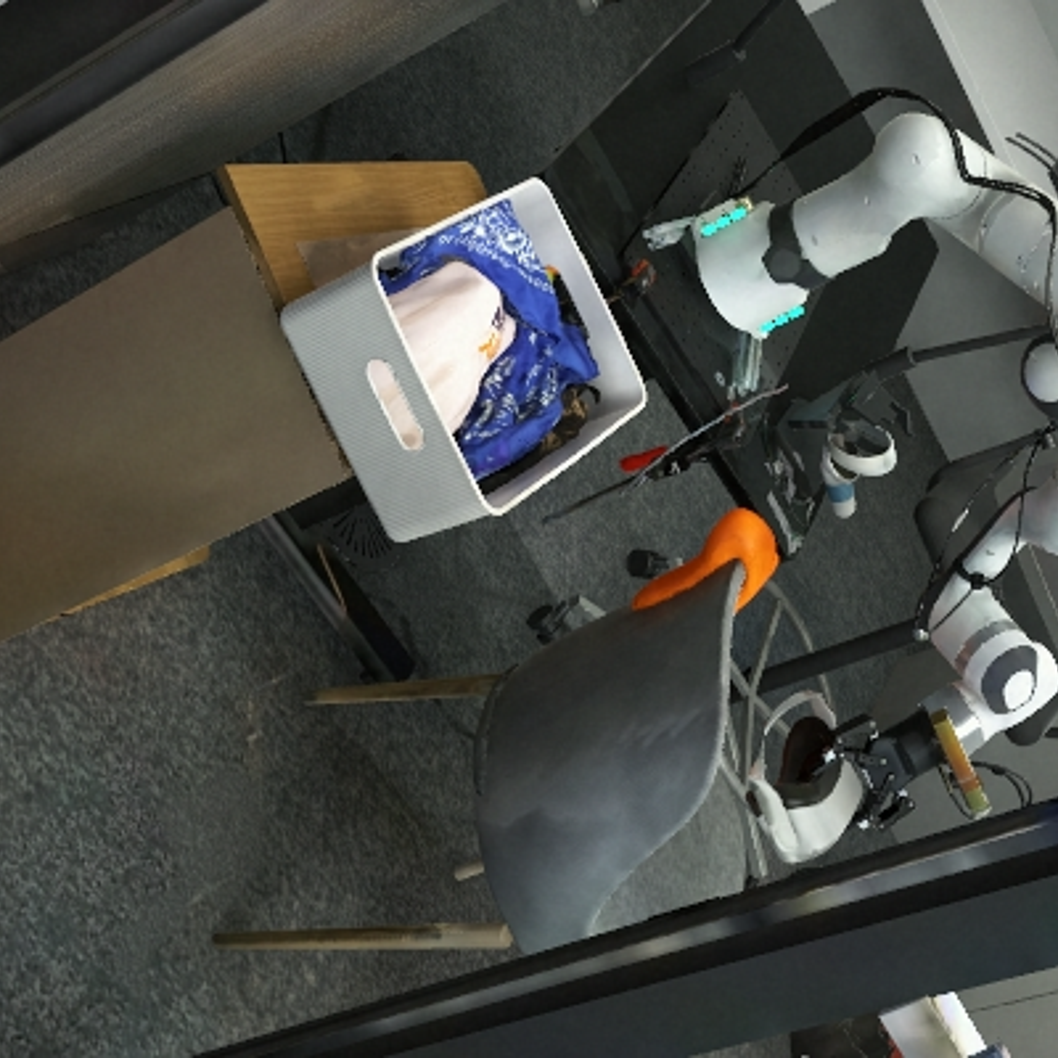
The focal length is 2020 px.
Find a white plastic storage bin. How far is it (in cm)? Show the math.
Position in the image: (411, 480)
Edges: (405, 238), (532, 491)
Size in pixels = √((532 − 405)² + (491 − 238)²) = 283 px
Actual size ≈ 29.8 cm
Distance = focal length × actual size / size in pixels = 2020 × 29.8 / 283 = 212.7 cm
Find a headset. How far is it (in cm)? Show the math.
Position in the image: (802, 802)
Edges: (772, 713), (827, 851)
Size in pixels = √((827 − 772)² + (851 − 713)²) = 149 px
Actual size ≈ 18.5 cm
Distance = focal length × actual size / size in pixels = 2020 × 18.5 / 149 = 250.8 cm
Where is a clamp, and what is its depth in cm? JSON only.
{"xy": [699, 450], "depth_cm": 257.3}
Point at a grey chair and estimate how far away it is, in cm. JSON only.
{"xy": [575, 731], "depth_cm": 245.2}
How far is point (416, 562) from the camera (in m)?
3.29
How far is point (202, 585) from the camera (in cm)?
284.5
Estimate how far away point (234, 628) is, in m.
2.87
